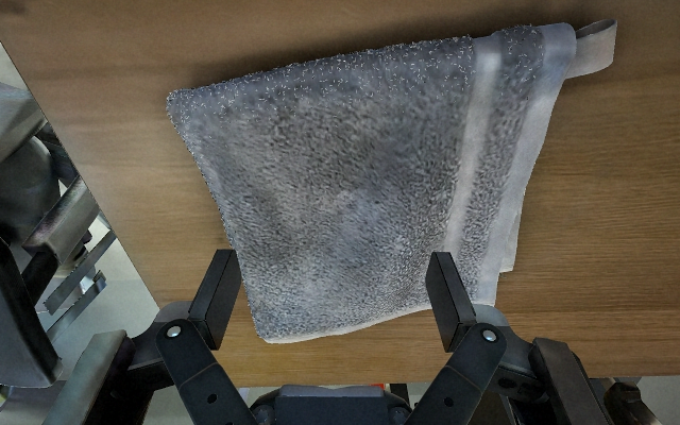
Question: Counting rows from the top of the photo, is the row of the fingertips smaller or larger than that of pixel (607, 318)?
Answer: The row number is smaller for the fingertips.

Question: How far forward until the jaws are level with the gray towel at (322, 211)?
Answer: 2.4 centimetres ahead.

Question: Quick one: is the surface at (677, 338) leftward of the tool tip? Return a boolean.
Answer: false

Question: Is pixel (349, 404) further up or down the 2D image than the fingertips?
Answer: Pixel (349, 404) is further down in the 2D image.

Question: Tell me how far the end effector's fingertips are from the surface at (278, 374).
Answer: 22.0 centimetres from the fingertips.

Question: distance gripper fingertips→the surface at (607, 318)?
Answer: Estimated at 25.6 centimetres.

